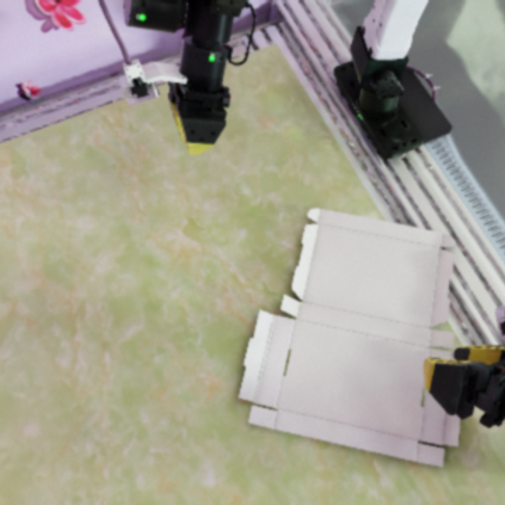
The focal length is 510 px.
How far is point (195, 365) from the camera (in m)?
0.72
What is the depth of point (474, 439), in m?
0.69
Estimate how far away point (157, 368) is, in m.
0.72
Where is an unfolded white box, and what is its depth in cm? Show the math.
Pixel: (383, 320)
Edge pixels: (342, 444), (389, 221)
Size in pixels = sqrt((389 - 342)^2 + (444 - 221)^2) = 228 px
Real size ≈ 33.8 cm
Distance = focal length * real size / size in pixels = 510 * 33.8 / 228 = 75.6 cm
